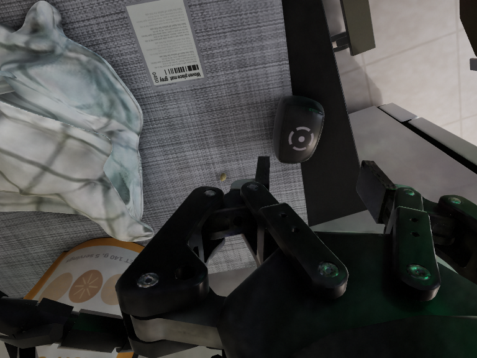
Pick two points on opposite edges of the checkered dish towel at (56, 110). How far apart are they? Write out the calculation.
True size ≈ 19.7 cm
Edge pixels: (56, 8), (56, 212)
Size in pixels = 212 - 8 = 204 px
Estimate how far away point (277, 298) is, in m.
0.073
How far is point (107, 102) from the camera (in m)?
0.231
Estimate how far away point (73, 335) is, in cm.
7.5
